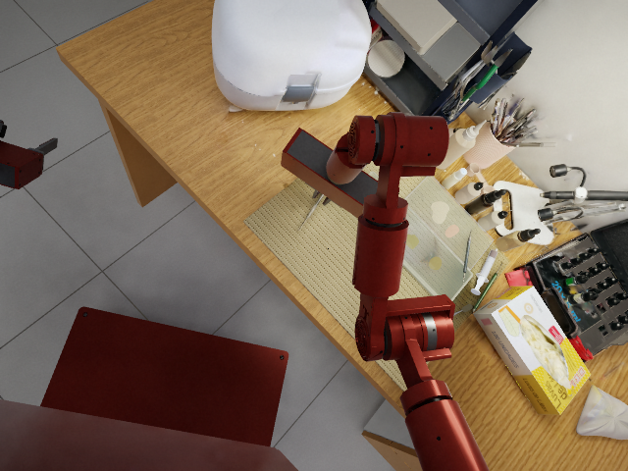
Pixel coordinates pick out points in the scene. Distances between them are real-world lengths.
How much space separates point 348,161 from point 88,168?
1.276 meters

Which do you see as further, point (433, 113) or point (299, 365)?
point (299, 365)

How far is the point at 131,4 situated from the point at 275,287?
130.7cm

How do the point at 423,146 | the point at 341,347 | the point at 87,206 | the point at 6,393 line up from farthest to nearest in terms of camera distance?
1. the point at 87,206
2. the point at 6,393
3. the point at 341,347
4. the point at 423,146

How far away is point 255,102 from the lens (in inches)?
28.59

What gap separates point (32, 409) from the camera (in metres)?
0.345

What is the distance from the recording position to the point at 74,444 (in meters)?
0.255

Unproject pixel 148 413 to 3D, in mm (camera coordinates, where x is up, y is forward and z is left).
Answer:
(-445, 1008, 413)

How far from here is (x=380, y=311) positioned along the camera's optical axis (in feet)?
1.650

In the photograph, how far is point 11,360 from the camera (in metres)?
1.191

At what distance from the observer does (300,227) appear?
0.732 m

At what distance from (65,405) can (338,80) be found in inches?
38.16

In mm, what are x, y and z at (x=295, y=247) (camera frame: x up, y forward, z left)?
(-22, 723, 32)

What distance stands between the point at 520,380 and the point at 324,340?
30.96 inches

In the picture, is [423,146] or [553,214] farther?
[553,214]

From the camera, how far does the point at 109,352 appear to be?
1026 mm

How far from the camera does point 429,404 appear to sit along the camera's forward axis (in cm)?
45.3
